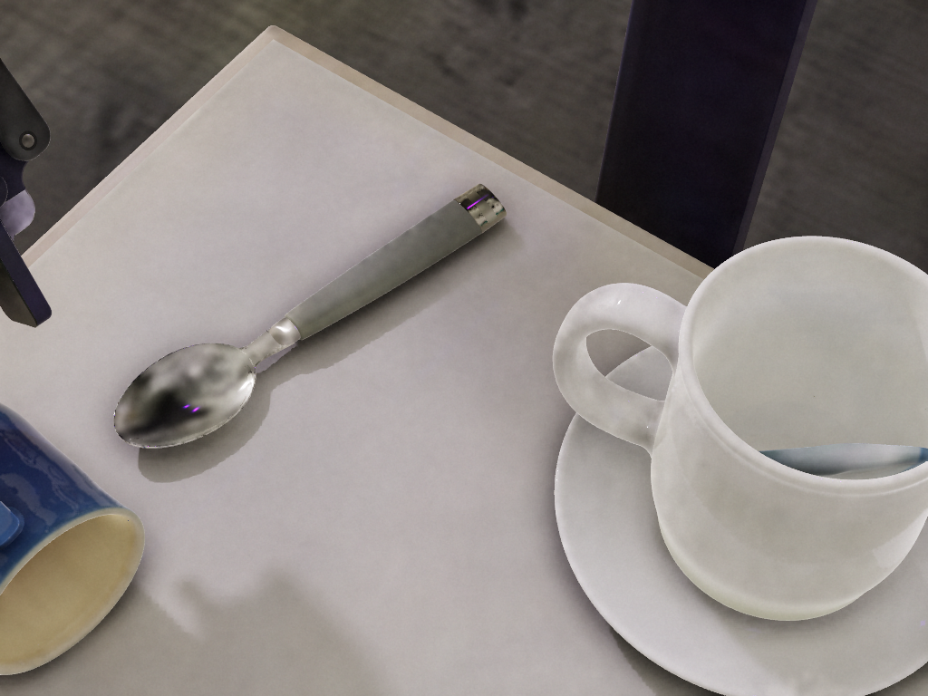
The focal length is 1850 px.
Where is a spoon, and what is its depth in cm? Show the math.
Pixel: (175, 399)
Edges: (117, 433), (487, 229)
Span in pixels = sqrt((487 - 117)**2 + (433 - 229)**2) = 423 px
Actual span ~ 15.3 cm
Depth = focal length * actual span / span in pixels = 1850 * 15.3 / 423 = 66.9 cm
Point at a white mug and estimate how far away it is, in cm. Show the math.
Pixel: (809, 552)
Edges: (740, 251), (740, 611)
Span in pixels = 611 - 251 = 360 px
Actual span ~ 11.3 cm
Depth = focal length * actual span / span in pixels = 1850 * 11.3 / 360 = 58.1 cm
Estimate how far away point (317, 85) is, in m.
0.71
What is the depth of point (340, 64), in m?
0.72
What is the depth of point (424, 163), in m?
0.69
